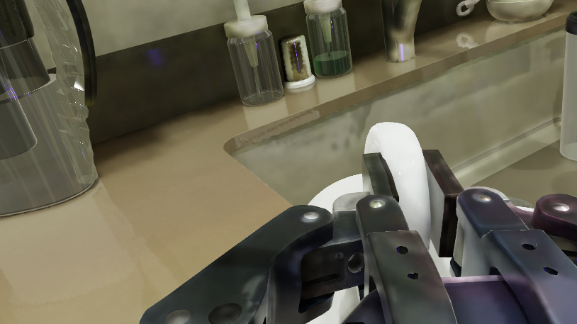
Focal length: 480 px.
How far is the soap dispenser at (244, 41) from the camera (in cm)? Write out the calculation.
Physical span: about 6.3 cm
Edge pixels: (227, 43), (272, 38)
Span in the image = sqrt((272 - 227)^2 + (43 - 38)^2) = 45 px
Distance = focal length * physical span / span in the image = 480 * 6.3 / 45 = 67.2 cm
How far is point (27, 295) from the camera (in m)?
0.389
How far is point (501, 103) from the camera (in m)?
0.871
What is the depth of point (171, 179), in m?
0.534
